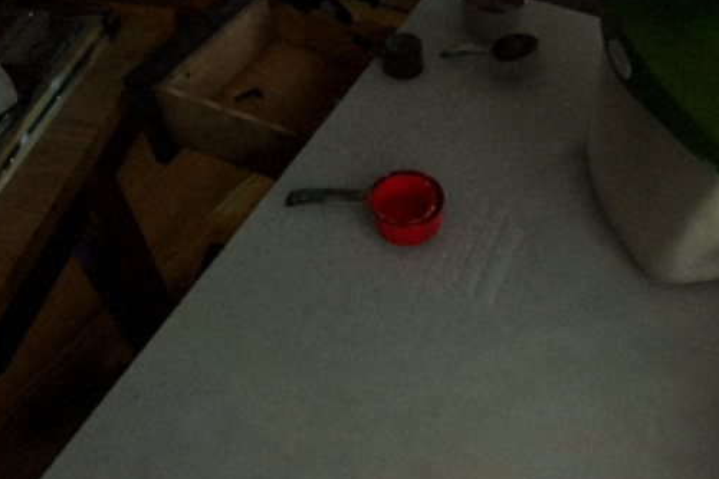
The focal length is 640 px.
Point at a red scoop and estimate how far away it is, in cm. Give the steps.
Location: (407, 209)
Edge pixels: (295, 200), (435, 200)
Apparent size = 435 - 295 = 140 px
Real size ≈ 13.5 cm
Distance from the camera = focal length · real size / apparent size = 640 · 13.5 / 140 = 61.7 cm
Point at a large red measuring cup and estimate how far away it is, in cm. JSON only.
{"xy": [411, 235], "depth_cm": 60.0}
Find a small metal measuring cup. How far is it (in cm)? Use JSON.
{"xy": [509, 46], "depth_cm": 80.3}
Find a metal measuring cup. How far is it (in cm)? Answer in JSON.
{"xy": [407, 46], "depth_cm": 76.9}
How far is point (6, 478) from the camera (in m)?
1.292
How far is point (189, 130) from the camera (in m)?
0.881
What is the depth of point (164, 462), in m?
0.479
